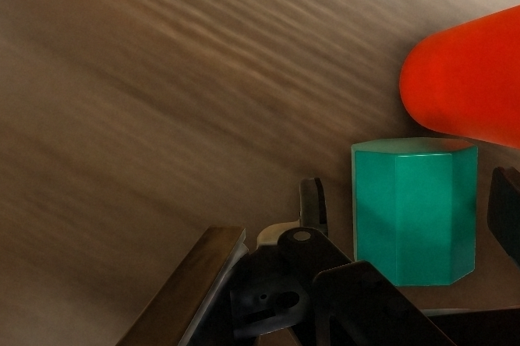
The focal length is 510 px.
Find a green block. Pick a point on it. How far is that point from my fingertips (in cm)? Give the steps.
Where the fingertips would meet: at (404, 194), depth ≈ 17.1 cm
Green block: at (429, 195), depth ≈ 14.5 cm
Ahead = object depth − fingertip depth = 14.5 − 17.1 = -2.6 cm
Right of the fingertips ≈ 0.2 cm
Down from the fingertips ≈ 0.0 cm
Distance = √(ahead² + right² + down²) = √((-2.6)² + 0.2² + 0.0²) = 2.6 cm
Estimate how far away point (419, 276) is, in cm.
15.0
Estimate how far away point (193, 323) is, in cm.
9.0
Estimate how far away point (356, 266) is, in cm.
10.1
